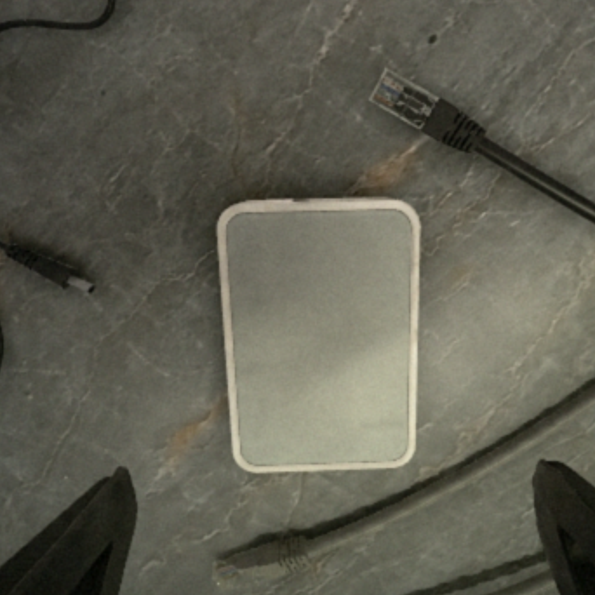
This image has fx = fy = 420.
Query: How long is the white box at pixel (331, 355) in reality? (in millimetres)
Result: 102 mm
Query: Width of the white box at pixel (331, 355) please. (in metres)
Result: 0.069 m
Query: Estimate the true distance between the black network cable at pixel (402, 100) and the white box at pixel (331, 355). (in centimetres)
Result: 9.4 cm
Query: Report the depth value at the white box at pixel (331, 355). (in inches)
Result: 5.9 in
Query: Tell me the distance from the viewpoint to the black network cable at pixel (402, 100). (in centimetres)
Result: 14.4 cm
